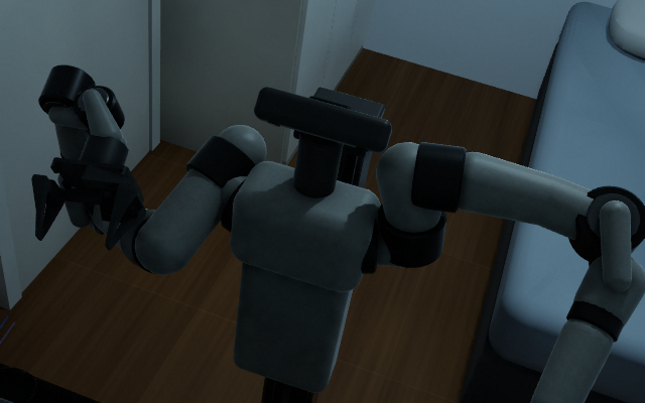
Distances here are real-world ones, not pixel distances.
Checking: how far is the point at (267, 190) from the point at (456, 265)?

1.76 m

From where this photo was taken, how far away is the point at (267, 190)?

1.11 m

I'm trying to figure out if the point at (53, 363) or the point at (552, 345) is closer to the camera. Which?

the point at (552, 345)

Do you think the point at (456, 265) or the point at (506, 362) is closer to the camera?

the point at (506, 362)

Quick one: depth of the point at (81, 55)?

2.31 m

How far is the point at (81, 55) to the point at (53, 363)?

0.87 m

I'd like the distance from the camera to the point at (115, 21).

2.44 m

